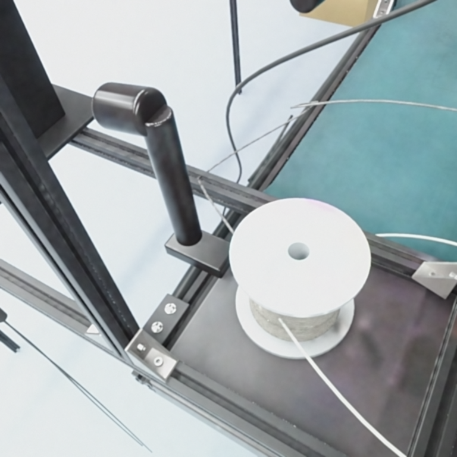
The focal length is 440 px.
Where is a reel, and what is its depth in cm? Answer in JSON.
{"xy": [299, 239], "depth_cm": 31.8}
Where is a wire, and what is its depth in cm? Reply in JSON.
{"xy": [310, 103], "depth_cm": 47.8}
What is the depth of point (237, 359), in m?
0.35
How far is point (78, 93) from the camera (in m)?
0.53
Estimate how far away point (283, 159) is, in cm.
47.9
